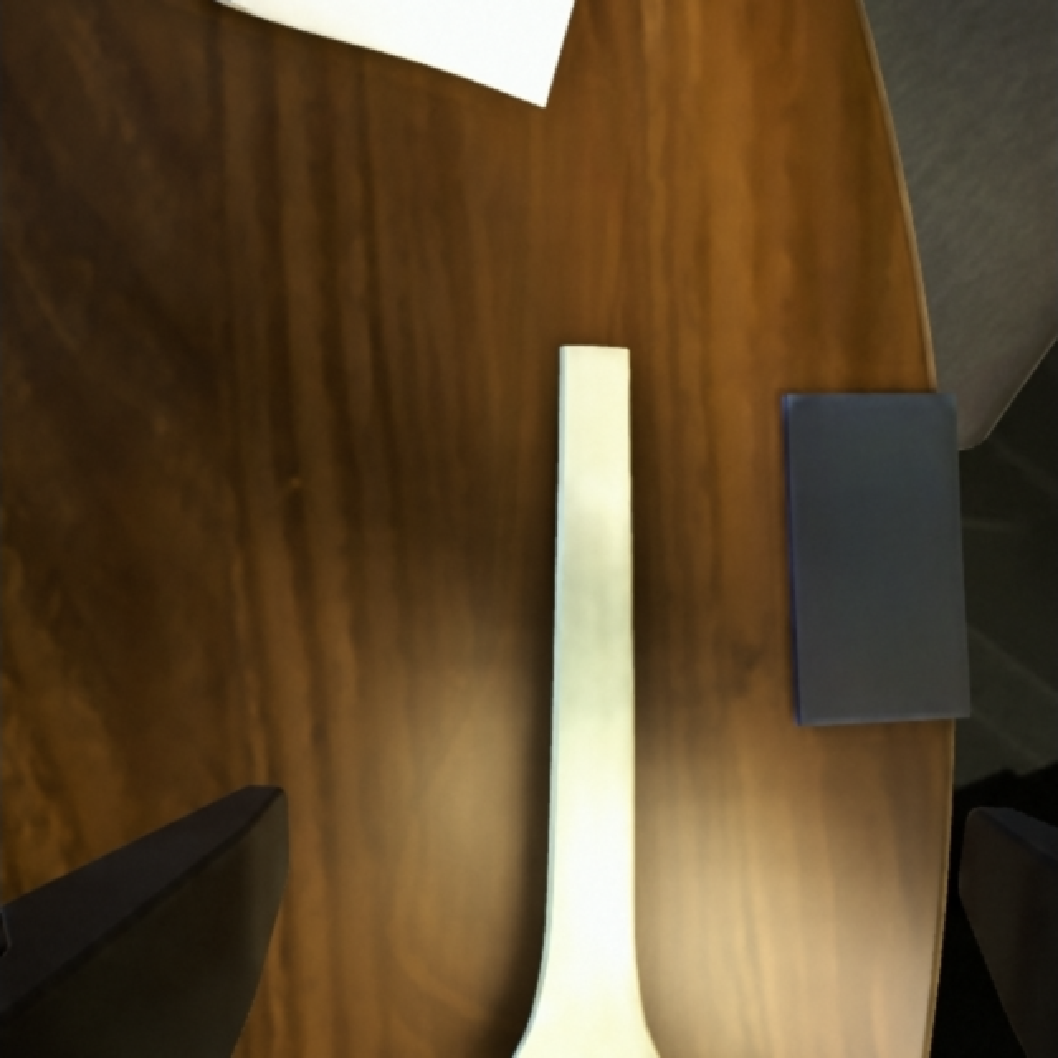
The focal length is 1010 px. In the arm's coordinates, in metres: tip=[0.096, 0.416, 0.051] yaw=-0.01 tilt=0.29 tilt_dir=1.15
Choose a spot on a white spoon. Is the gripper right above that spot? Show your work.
White spoon: at (600, 781)
Spot straight below the gripper: (579, 787)
Offset right in the picture ≈ 0.003 m
Offset up in the picture ≈ 0.000 m
Picture right, in the arm's axes = (cos(yaw), sin(yaw)) = (cos(-0.01), sin(-0.01)) = (1.000, -0.010)
Picture up, in the arm's axes = (-sin(yaw), cos(yaw)) = (0.010, 1.000)
Move = offset right · picture right + offset up · picture up = 0.003 · (1.000, -0.010) + 0.000 · (0.010, 1.000) = (0.003, 0.000) m
Target = tip + move = (0.096, 0.416) + (0.003, 0.000) = (0.099, 0.416) m
Length of the move = √(0.003² + 0.000²) = 0.003 m
Lined up (within 0.02 m)? 0.003 < 0.02, so yes
